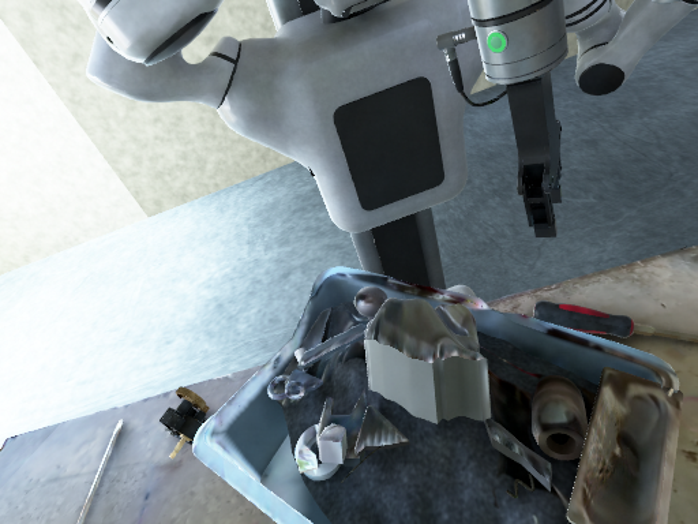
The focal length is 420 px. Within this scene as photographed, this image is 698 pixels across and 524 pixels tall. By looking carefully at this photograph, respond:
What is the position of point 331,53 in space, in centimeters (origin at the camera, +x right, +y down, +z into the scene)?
(-1.8, -22.2, 45.1)

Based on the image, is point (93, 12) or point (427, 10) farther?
point (427, 10)

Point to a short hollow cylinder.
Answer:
(556, 390)

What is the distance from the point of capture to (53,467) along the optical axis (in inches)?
22.76

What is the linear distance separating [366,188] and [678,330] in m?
0.40

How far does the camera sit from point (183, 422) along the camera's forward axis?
525 mm

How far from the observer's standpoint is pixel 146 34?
228 millimetres

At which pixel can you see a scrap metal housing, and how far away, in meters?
(446,371), 0.307 meters

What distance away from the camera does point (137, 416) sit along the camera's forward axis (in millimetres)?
602

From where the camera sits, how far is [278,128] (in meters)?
0.50

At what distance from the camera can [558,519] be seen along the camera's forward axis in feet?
0.99

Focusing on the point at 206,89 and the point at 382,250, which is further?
the point at 382,250

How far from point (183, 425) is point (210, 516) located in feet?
0.36

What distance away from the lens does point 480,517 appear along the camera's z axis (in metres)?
0.32

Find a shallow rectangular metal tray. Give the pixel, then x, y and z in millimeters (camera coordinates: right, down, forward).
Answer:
[622, 476], at (193, 152, 298)

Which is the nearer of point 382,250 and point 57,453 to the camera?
point 57,453

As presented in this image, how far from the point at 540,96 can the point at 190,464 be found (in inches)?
21.46

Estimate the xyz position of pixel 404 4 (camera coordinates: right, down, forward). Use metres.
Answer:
(0.060, -0.277, 0.455)

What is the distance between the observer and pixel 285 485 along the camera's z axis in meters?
0.47

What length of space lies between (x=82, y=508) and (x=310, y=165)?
511 millimetres
